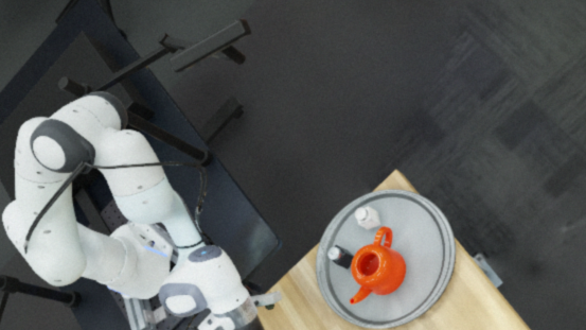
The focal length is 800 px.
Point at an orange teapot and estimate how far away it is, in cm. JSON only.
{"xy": [375, 259], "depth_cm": 183.7}
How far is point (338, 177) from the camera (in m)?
2.85
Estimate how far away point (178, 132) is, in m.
2.21
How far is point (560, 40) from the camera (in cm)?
258.4
